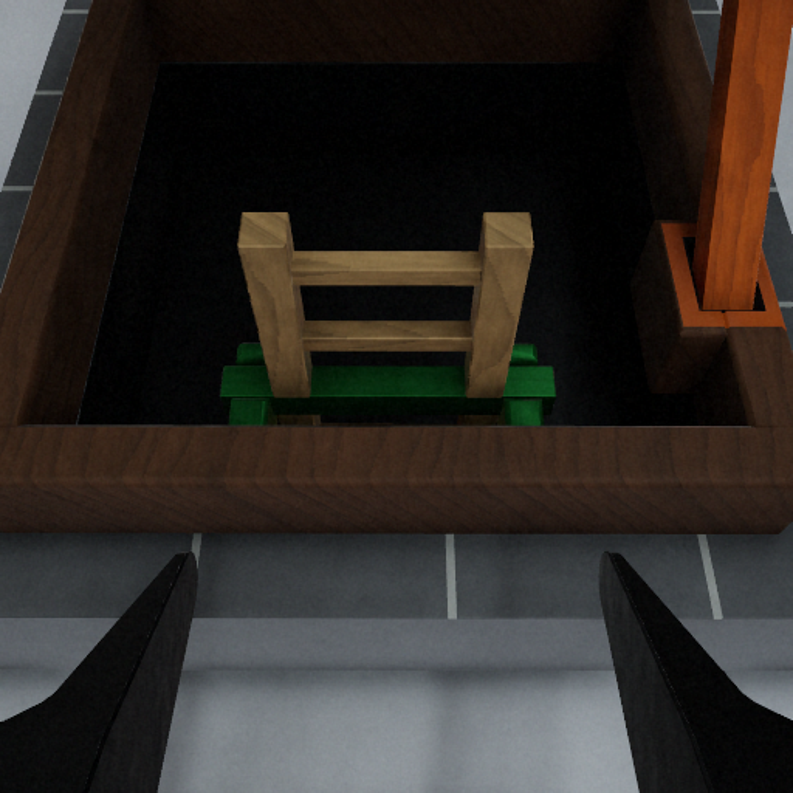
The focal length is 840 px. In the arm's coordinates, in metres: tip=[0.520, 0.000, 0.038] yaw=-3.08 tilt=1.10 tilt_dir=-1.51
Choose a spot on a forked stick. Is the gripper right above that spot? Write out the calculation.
Forked stick: pixel (724, 233)
Where the gripper would land: (397, 694)
Offset right in the picture ≈ 0.061 m
Offset up in the picture ≈ 0.068 m
Picture right, in the arm's axes = (cos(yaw), sin(yaw)) = (cos(-3.08), sin(-3.08)) = (-0.998, -0.062)
Picture up, in the arm's axes = (-sin(yaw), cos(yaw)) = (0.062, -0.998)
Move = offset right * picture right + offset up * picture up = 0.061 * (-0.998, -0.062) + 0.068 * (0.062, -0.998) = (-0.057, -0.072) m
Target = tip + move = (0.520, 0.000) + (-0.057, -0.072) = (0.463, -0.072) m
Distance to move = sqrt((-0.057)^2 + (-0.072)^2) = 0.092 m
Lined up (within 0.02 m)? 0.092 >= 0.02, so no
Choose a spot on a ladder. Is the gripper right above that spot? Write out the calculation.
Ladder: pixel (391, 386)
Where the gripper would land: (397, 694)
Offset right in the picture ≈ -0.001 m
Offset up in the picture ≈ 0.044 m
Picture right, in the arm's axes = (cos(yaw), sin(yaw)) = (cos(-3.08), sin(-3.08)) = (-0.998, -0.062)
Picture up, in the arm's axes = (-sin(yaw), cos(yaw)) = (0.062, -0.998)
Move = offset right * picture right + offset up * picture up = -0.001 * (-0.998, -0.062) + 0.044 * (0.062, -0.998) = (0.004, -0.044) m
Target = tip + move = (0.520, 0.000) + (0.004, -0.044) = (0.524, -0.044) m
Distance to move = sqrt(0.004^2 + (-0.044)^2) = 0.044 m
Lined up (within 0.02 m)? 0.044 >= 0.02, so no
